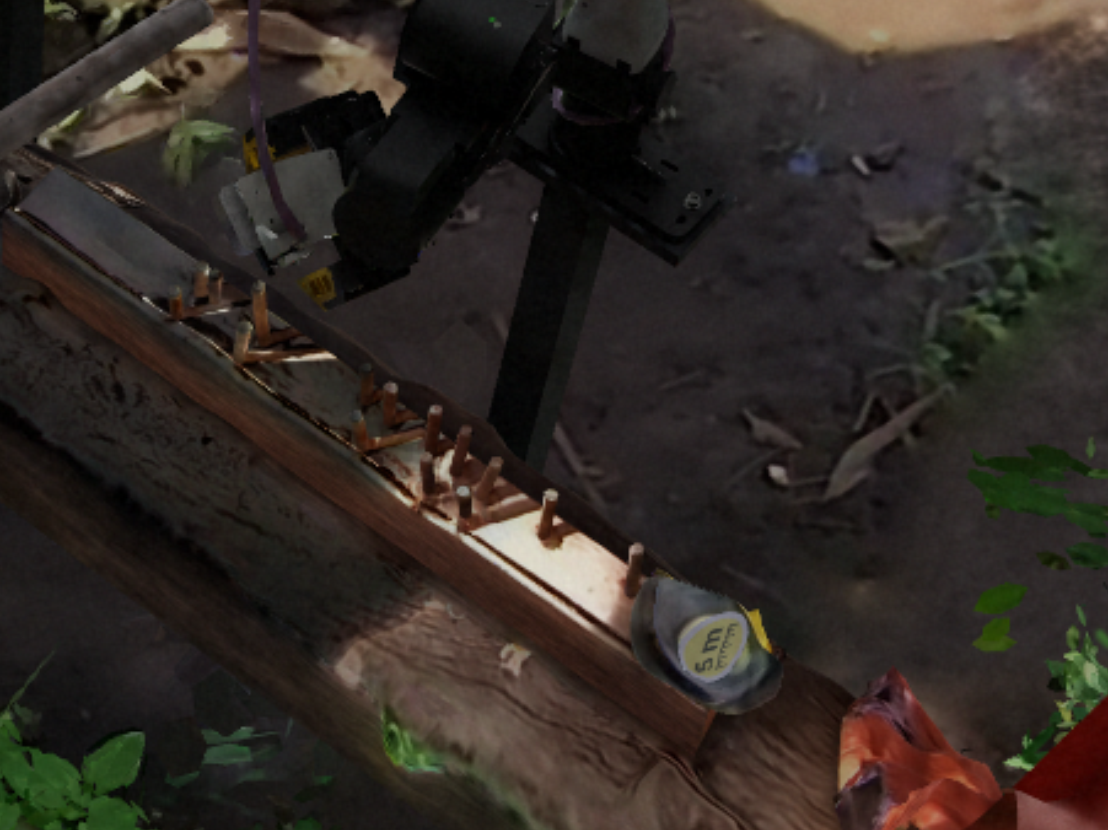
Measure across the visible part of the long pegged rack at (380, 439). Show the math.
Actual span ≈ 7.9 cm
Edges: (336, 503), (405, 405)
Span in pixels = √((405 − 336)² + (503 − 405)²) = 120 px
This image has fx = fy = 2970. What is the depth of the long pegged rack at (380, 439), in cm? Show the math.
Depth = focal length × actual span / span in pixels = 2970 × 7.9 / 120 = 195.5 cm
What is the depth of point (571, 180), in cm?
216.5
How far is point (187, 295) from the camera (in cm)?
197.7
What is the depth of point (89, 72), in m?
1.972
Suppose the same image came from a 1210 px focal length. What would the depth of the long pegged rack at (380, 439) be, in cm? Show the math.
Depth = focal length × actual span / span in pixels = 1210 × 7.9 / 120 = 79.7 cm
